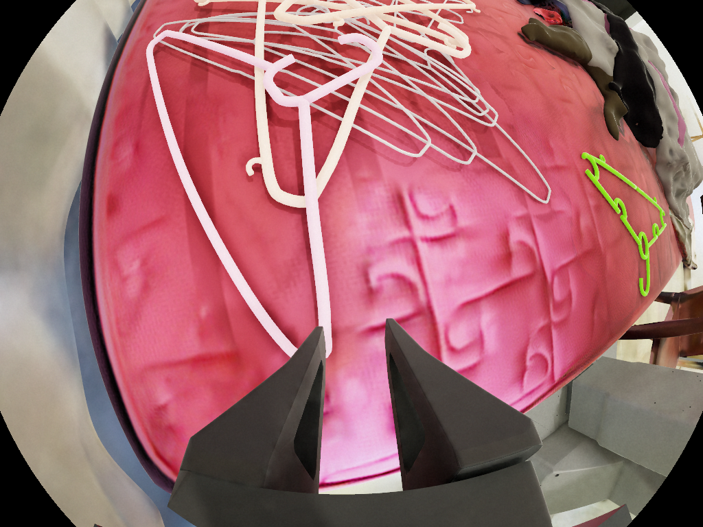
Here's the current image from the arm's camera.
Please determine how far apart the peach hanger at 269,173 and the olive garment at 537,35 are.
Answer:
around 21.1 inches
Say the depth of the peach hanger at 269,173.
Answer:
around 7.1 inches
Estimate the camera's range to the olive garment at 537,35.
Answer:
around 10.2 inches
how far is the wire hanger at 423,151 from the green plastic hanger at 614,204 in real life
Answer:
around 13.6 inches
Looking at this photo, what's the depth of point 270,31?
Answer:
around 8.1 inches
